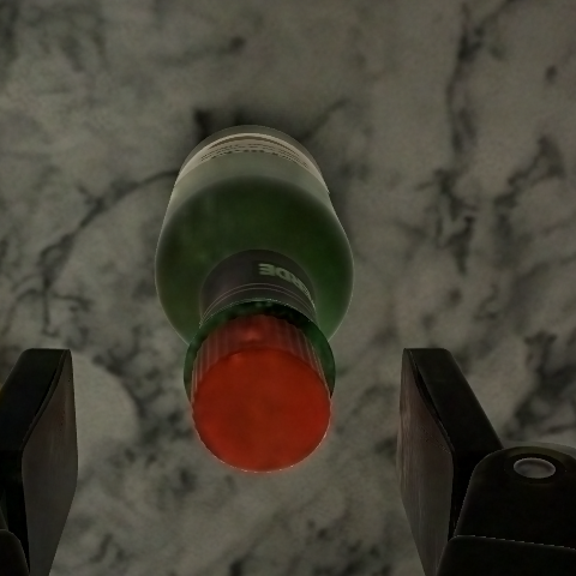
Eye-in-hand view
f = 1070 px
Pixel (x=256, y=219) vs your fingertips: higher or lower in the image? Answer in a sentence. Pixel (x=256, y=219) is higher in the image.
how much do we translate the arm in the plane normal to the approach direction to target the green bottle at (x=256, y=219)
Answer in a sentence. The lateral and vertical move bringing the gripper in line with the green bottle at (x=256, y=219) is 5mm right and 8mm up.
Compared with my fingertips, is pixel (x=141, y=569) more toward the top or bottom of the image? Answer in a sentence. Pixel (x=141, y=569) is closer to the bottom edge than the fingertips.
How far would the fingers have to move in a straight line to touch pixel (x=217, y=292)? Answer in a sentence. Distance from the claw tips to pixel (x=217, y=292) is estimated at 57mm.
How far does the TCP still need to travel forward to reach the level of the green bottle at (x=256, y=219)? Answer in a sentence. Along where the gripper points, the separation between its tips and the green bottle at (x=256, y=219) is 84mm.
